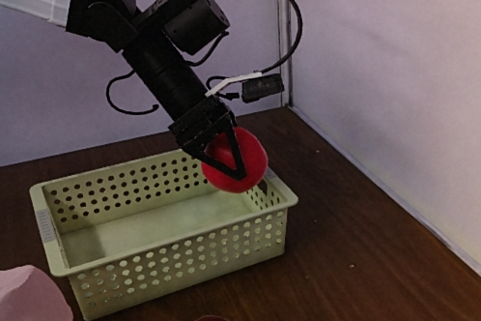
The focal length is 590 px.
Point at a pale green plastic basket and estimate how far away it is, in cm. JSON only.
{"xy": [189, 225], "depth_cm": 83.7}
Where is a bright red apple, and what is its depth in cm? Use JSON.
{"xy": [248, 147], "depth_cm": 71.2}
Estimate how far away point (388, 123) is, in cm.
91.7
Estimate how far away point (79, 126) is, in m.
1.097
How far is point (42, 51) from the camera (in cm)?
100.8
